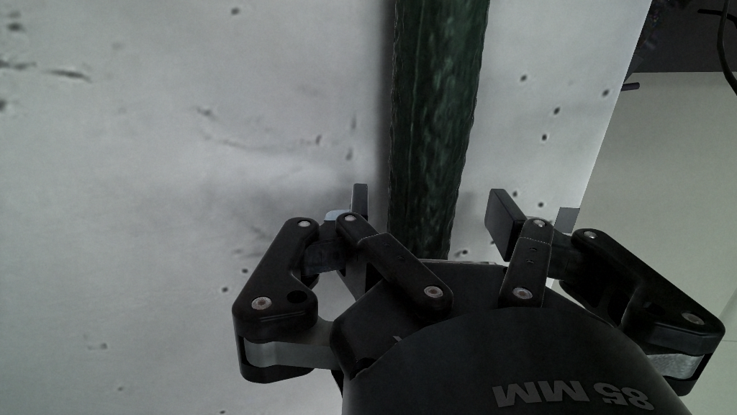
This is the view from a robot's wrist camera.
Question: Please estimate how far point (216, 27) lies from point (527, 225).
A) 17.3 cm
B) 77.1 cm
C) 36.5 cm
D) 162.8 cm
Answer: A

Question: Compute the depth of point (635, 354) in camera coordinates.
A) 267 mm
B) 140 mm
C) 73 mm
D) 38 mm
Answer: C

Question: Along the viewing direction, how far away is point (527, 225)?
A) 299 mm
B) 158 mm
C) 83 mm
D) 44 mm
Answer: B

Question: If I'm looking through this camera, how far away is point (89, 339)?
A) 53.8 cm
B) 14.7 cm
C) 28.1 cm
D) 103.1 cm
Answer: C

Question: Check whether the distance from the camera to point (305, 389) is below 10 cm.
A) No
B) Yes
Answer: A

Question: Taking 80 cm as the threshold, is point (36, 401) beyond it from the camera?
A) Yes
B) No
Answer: B

